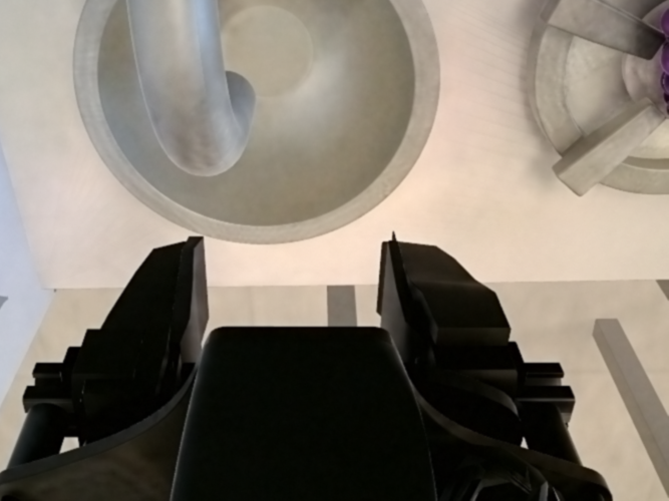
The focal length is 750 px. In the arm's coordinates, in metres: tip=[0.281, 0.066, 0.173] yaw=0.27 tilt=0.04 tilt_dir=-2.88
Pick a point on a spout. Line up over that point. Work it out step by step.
Spout: pixel (181, 86)
Where the gripper would land: (306, 1)
Offset right in the picture ≈ -0.024 m
Offset up in the picture ≈ 0.044 m (as if seen from straight overhead; perspective puts the point's pixel below the landing spot)
Picture right, in the arm's axes = (cos(yaw), sin(yaw)) = (cos(0.27), sin(0.27)) = (0.964, 0.267)
Picture up, in the arm's axes = (-sin(yaw), cos(yaw)) = (-0.267, 0.964)
Move = offset right * picture right + offset up * picture up = -0.024 * (0.964, 0.267) + 0.044 * (-0.267, 0.964) = (-0.035, 0.036) m
Goal = tip + move = (0.281, 0.066) + (-0.035, 0.036) = (0.246, 0.102) m
Length of the move = sqrt((-0.035)^2 + 0.036^2) = 0.050 m
Lined up to begin with (within 0.02 m)? 0.050 >= 0.02, so no
